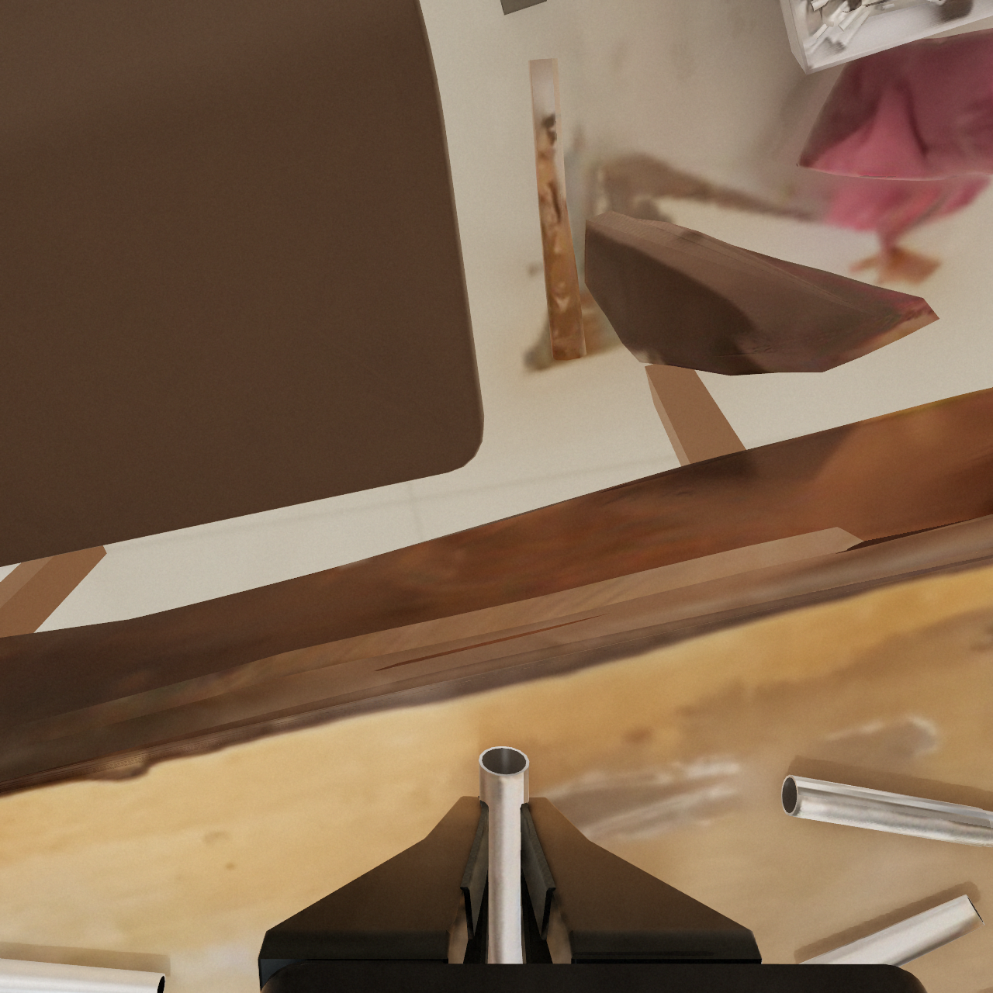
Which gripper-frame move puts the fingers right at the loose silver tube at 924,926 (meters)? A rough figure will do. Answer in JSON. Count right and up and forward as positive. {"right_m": 0.09, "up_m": -0.03, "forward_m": 0.01}
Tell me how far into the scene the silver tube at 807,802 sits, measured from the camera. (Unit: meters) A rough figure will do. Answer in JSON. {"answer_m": 0.18}
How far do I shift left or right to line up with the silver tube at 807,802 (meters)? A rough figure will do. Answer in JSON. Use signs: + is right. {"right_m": 0.06}
